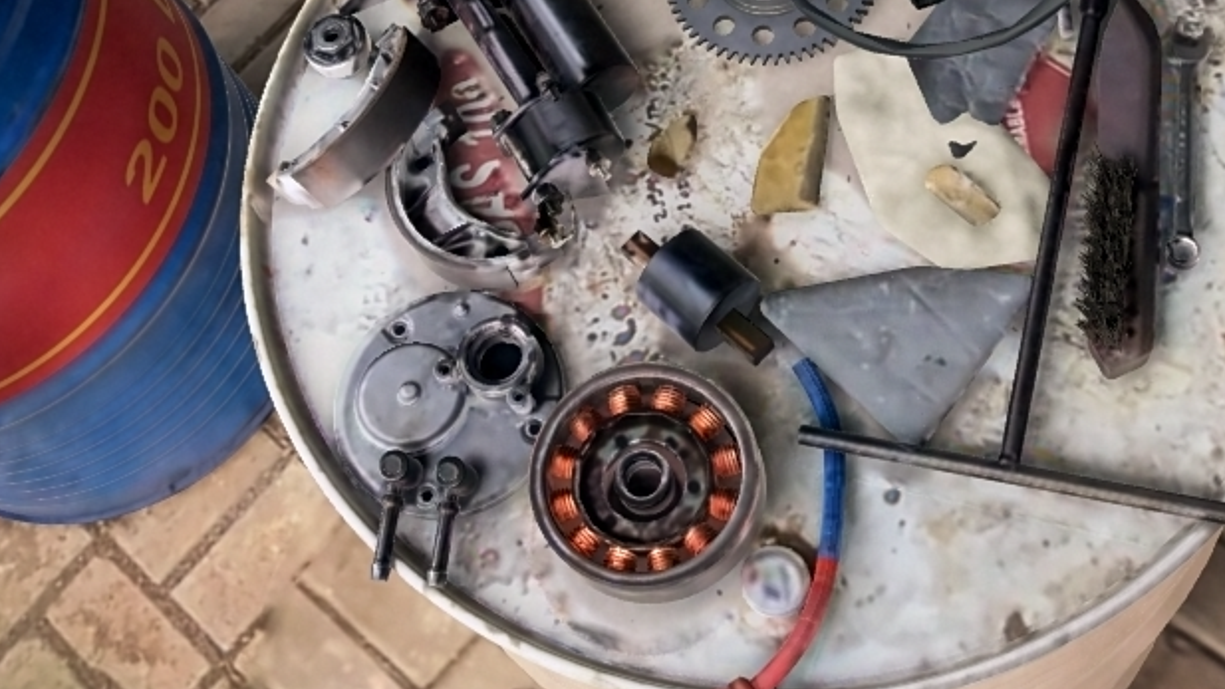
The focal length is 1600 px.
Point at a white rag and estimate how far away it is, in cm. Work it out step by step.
Location: (890, 100)
Edges: (887, 230), (967, 111)
Apparent size = sqrt((967 - 887)^2 + (230 - 111)^2) = 143 px
Actual size ≈ 7.6 cm
Distance = focal length * actual size / apparent size = 1600 * 7.6 / 143 = 85.0 cm
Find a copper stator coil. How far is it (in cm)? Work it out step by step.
Location: (620, 503)
Edges: (564, 396), (734, 566)
Apparent size = sqrt((734 - 564)^2 + (566 - 396)^2) = 240 px
Actual size ≈ 11.2 cm
Distance = focal length * actual size / apparent size = 1600 * 11.2 / 240 = 74.7 cm
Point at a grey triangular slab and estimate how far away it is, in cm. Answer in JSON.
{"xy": [950, 320], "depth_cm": 77.2}
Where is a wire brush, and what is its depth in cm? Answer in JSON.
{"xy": [1116, 235], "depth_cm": 75.5}
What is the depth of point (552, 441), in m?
0.755
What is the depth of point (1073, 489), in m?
0.711
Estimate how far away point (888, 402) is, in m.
0.761
